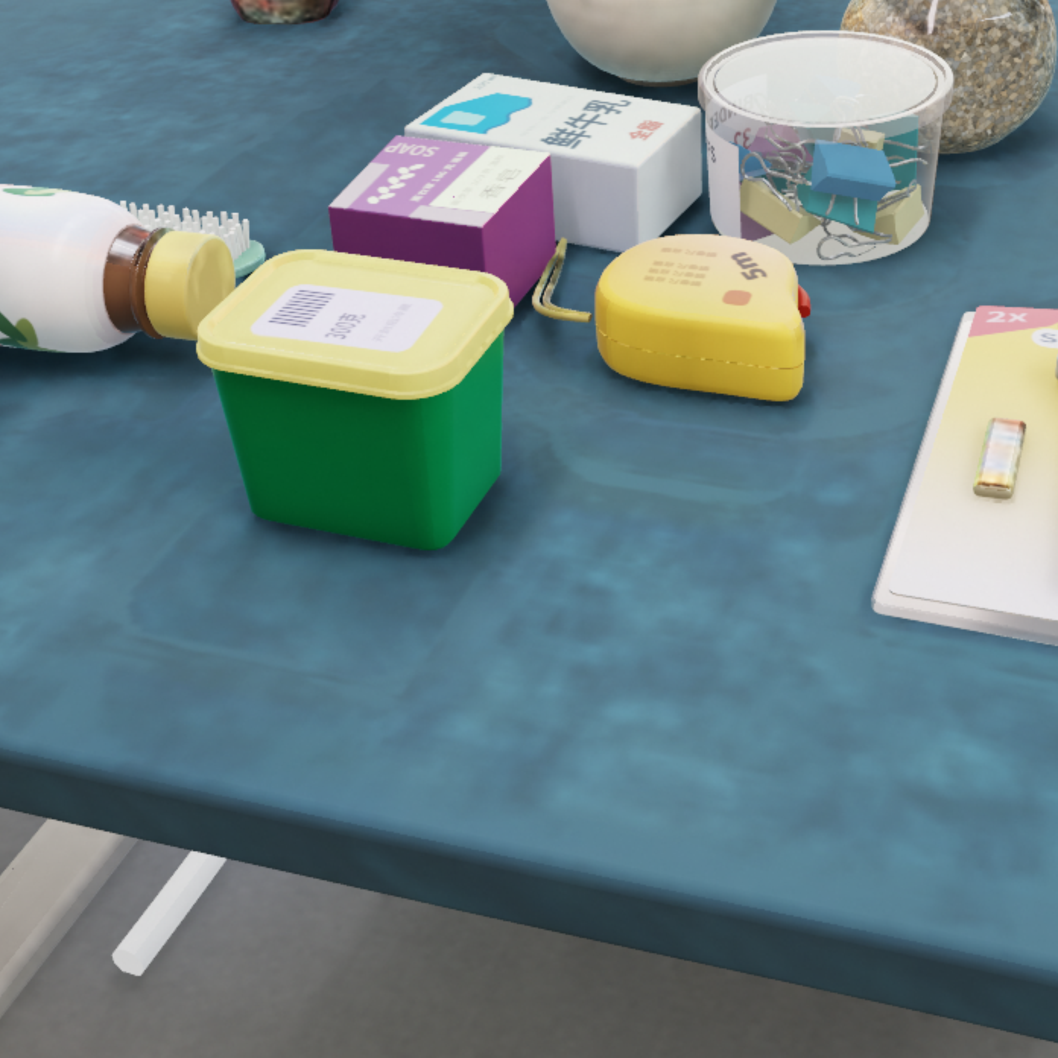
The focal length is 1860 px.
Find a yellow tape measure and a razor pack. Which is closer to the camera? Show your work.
Yellow tape measure: pixel (703, 292), depth ≈ 65.4 cm
Razor pack: pixel (1046, 520), depth ≈ 57.3 cm
Depths: 57.3 < 65.4
Closer: razor pack
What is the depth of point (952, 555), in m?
0.56
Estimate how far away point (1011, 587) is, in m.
0.55
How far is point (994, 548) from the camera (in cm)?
56.3
